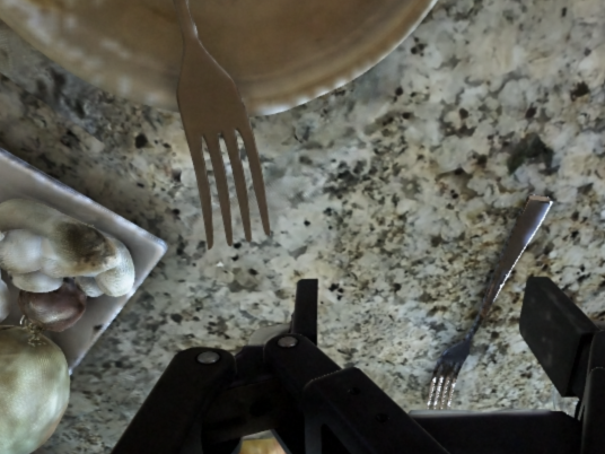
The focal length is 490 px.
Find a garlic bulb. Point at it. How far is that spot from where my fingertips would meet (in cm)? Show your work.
Where the fingertips would meet: pixel (417, 294), depth: about 17.1 cm
Garlic bulb: pixel (49, 243), depth: about 26.0 cm
Forward = object depth - fingertip depth = 26.0 - 17.1 = 8.9 cm
Right of the fingertips: about -18.3 cm
Down from the fingertips: about -2.4 cm
Total distance = sqrt(forward^2 + right^2 + down^2) = sqrt(8.9^2 + (-18.3)^2 + (-2.4)^2) = 20.5 cm
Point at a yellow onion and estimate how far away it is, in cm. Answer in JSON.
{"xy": [25, 387], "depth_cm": 28.9}
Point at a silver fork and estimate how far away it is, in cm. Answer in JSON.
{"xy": [516, 236], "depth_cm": 33.3}
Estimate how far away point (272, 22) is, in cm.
21.0
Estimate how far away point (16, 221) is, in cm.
26.3
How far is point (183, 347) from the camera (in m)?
0.381
